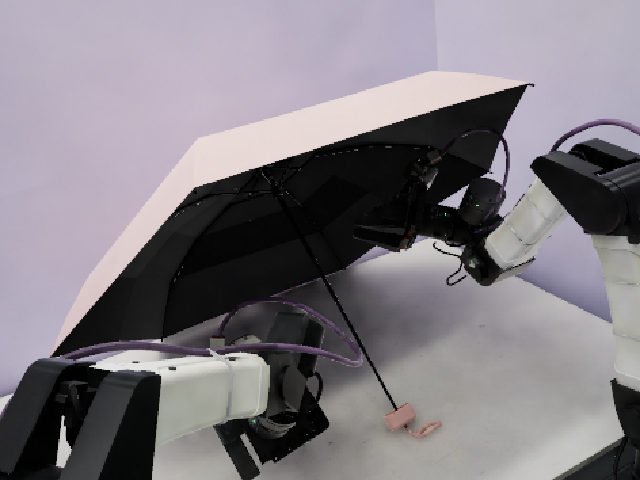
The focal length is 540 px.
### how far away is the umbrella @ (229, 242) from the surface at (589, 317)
The distance is about 72.5 cm.

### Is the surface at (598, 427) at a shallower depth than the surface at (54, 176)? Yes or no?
yes

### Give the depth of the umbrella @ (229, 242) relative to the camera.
Maybe 115.2 cm.

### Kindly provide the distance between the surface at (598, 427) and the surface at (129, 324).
Roughly 79.6 cm.

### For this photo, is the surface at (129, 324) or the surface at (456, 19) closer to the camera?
That's the surface at (129, 324).

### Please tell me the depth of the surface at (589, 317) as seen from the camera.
104.3 cm from the camera.

